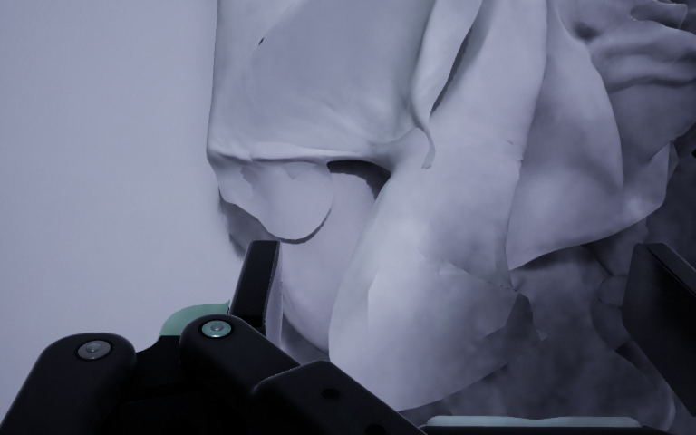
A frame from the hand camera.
**How far away does the spot at (391, 214) sit from the point where this was shot?**
The camera is separated from the spot at (391, 214) by 16.6 centimetres.

**How far away does the spot at (590, 9) sit from the point where this was shot?**
The camera is separated from the spot at (590, 9) by 18.1 centimetres.

**How far away does the spot at (116, 376) sit from the point where this was shot?**
The camera is separated from the spot at (116, 376) by 10.0 centimetres.

**How far away does the spot at (166, 185) sit from the point where this was shot?**
The camera is separated from the spot at (166, 185) by 28.7 centimetres.

**How far away does the spot at (626, 116) sit from the point where this was shot?**
The camera is separated from the spot at (626, 116) by 19.4 centimetres.

**How far away does the spot at (284, 111) sit from the point where this was shot?**
The camera is separated from the spot at (284, 111) by 20.9 centimetres.

**What distance separates the spot at (160, 316) from the camera?**
Measured from the camera, the spot at (160, 316) is 31.1 centimetres away.

